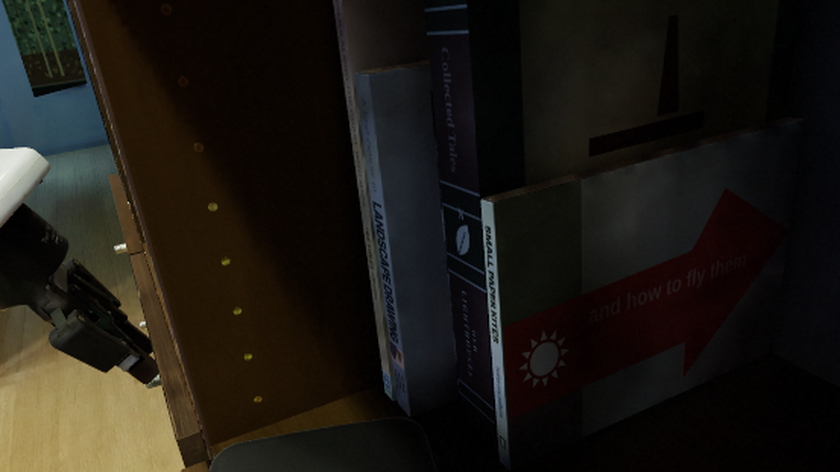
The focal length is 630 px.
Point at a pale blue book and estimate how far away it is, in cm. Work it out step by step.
Position in the image: (413, 210)
Edge pixels: (392, 65), (426, 411)
Size in the image = √((426 - 392)² + (411 - 65)²) = 348 px
Physical size ≈ 20.6 cm
Depth = focal length · physical size / size in the image = 630 · 20.6 / 348 = 37.3 cm
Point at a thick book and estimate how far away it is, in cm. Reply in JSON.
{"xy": [647, 58], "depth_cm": 31.1}
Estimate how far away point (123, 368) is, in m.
0.524
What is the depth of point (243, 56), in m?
0.308
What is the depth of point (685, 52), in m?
0.320
